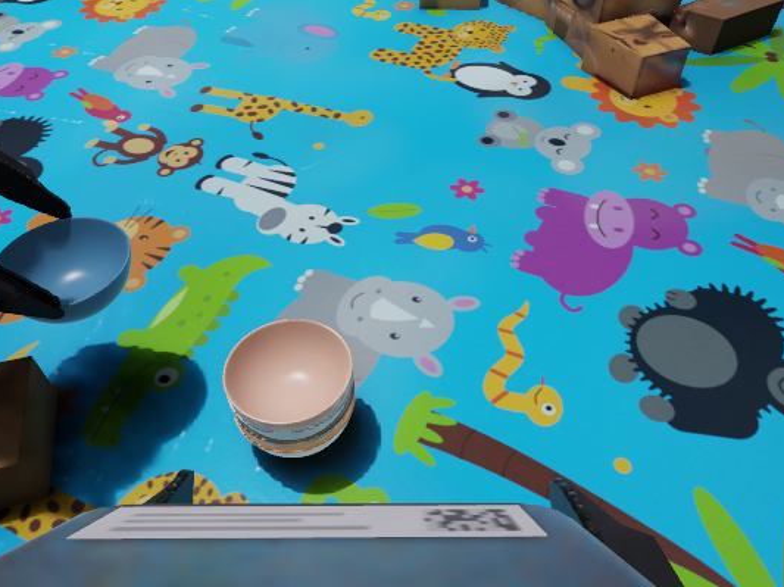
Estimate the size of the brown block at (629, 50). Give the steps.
Actual size: about 11.9 cm
Edge pixels: (590, 27), (679, 80)
Size in pixels = sqrt((679 - 590)^2 + (80 - 27)^2) = 104 px
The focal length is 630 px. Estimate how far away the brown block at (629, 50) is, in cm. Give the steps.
Distance from the camera = focal length * actual size / size in pixels = 630 * 11.9 / 104 = 72.1 cm
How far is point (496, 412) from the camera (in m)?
0.44
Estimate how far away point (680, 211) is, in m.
0.59
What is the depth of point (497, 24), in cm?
85.2
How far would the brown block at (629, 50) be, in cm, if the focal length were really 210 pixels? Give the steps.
Distance from the camera = focal length * actual size / size in pixels = 210 * 11.9 / 104 = 24.0 cm
